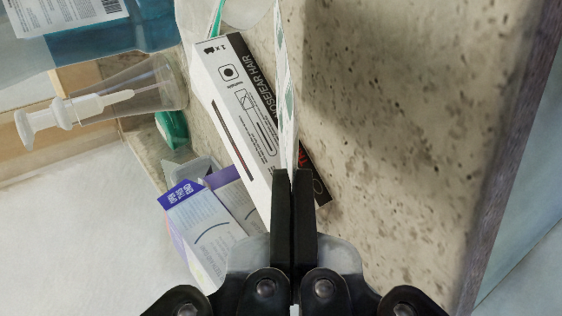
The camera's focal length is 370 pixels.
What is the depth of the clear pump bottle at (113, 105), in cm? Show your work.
True size ≈ 14.5 cm
Endpoints: (73, 124), (183, 74)
Size in the image = √((183 − 73)² + (124 − 74)²) = 121 px
Depth = focal length × true size / size in the image = 370 × 14.5 / 121 = 44.3 cm
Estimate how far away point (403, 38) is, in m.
0.171
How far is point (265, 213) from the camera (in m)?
0.280
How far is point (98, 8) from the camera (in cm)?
37.0
